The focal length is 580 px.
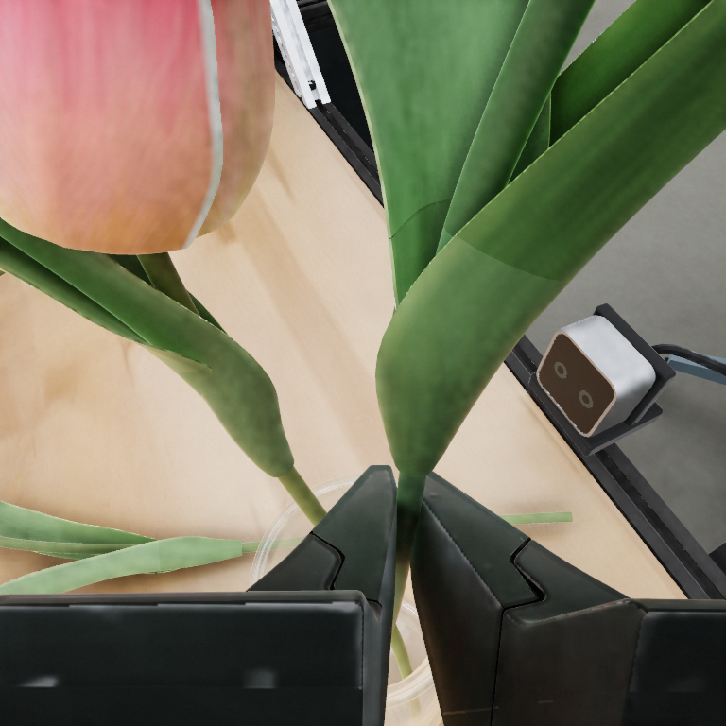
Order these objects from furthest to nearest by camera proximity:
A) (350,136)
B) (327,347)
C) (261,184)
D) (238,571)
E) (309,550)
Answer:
(350,136), (261,184), (327,347), (238,571), (309,550)

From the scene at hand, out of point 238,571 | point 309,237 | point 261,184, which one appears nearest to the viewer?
point 238,571

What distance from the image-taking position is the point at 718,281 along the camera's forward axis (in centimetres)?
138.5

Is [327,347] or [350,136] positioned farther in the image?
[350,136]

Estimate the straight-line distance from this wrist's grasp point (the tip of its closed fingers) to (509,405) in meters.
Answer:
0.20

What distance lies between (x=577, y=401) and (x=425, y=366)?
226mm

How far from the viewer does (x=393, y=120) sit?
5.1 centimetres

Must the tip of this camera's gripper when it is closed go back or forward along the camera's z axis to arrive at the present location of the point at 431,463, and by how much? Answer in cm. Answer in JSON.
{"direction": "back", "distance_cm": 3.2}

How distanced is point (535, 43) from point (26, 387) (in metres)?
0.34

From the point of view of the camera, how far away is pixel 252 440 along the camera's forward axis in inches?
4.08

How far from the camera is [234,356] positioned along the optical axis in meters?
0.09

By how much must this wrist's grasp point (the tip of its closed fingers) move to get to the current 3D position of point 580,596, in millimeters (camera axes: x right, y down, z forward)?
(16, -2, -50)

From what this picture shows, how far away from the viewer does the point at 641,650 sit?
0.116 feet

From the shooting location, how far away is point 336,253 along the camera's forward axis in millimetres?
365

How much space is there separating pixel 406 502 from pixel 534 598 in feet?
0.09

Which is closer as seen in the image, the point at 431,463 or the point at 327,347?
the point at 431,463

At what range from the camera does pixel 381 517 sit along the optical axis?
0.08 m

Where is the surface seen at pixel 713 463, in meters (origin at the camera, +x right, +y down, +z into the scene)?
(0.678, 0.195, 1.128)

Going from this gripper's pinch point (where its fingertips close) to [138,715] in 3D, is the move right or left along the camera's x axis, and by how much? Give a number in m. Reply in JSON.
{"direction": "left", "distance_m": 0.021}

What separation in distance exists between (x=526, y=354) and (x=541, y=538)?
10.1 cm

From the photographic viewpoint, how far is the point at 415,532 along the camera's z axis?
0.10m

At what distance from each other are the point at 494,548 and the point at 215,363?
4.8cm

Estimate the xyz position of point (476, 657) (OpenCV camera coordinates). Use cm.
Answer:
(1.3, 3.4, 6.7)

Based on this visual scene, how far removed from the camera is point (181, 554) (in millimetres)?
249

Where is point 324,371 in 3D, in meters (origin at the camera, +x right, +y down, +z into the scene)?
(-0.021, 0.004, 0.315)

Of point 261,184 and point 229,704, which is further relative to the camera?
point 261,184

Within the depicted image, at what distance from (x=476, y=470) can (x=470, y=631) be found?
0.21 meters
